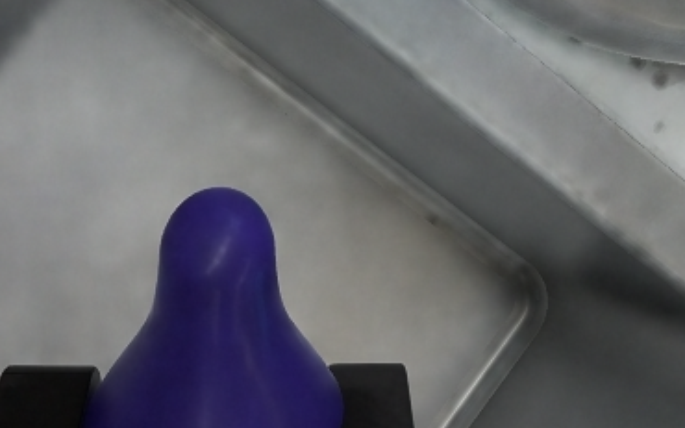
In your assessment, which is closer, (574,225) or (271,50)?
(574,225)

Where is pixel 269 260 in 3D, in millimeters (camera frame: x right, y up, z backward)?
(-5, -3, -83)

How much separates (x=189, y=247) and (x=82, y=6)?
18.5 centimetres

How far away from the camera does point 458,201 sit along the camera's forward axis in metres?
0.269

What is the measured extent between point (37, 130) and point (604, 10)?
12.2 centimetres

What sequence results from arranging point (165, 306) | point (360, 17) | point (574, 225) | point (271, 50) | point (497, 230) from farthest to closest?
point (497, 230)
point (271, 50)
point (574, 225)
point (360, 17)
point (165, 306)

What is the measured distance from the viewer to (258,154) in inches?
10.61

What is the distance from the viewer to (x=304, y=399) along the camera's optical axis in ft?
0.286

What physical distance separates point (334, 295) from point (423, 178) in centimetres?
3.4

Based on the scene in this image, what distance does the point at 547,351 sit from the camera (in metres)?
0.279

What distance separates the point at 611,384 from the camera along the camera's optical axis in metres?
0.253

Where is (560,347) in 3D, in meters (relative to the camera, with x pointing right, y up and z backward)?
(0.048, -0.030, -0.276)

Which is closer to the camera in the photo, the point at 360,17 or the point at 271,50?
the point at 360,17

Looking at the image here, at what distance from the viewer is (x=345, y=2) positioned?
0.197m

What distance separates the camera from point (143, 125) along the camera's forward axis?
263 mm

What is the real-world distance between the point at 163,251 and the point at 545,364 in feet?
0.669

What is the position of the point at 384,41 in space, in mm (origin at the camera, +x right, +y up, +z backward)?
(7, 28, -200)

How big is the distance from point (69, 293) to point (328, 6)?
101 mm

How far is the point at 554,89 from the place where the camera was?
0.210 m

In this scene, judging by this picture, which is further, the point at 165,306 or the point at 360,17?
the point at 360,17

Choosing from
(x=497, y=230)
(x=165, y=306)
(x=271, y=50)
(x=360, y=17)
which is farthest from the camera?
(x=497, y=230)

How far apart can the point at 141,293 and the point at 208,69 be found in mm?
51

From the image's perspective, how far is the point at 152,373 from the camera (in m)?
0.085
